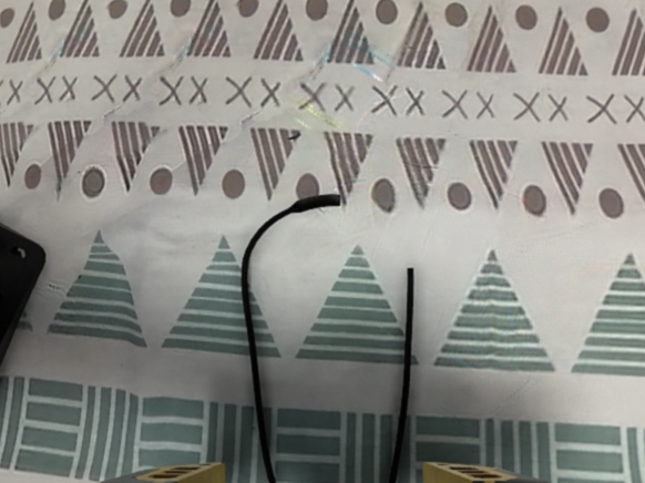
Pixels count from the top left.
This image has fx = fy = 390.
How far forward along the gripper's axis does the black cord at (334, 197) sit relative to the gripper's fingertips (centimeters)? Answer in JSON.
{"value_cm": 3.3}
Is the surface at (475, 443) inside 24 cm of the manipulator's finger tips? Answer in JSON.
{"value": true}
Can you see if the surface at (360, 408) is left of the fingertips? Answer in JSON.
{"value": false}
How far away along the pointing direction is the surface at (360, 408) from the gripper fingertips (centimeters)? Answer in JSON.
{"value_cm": 4.1}
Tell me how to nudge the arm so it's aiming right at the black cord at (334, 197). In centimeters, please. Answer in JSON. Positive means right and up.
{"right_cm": 0.6, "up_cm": 14.0}
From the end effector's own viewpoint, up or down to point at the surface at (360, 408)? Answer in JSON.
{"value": "up"}
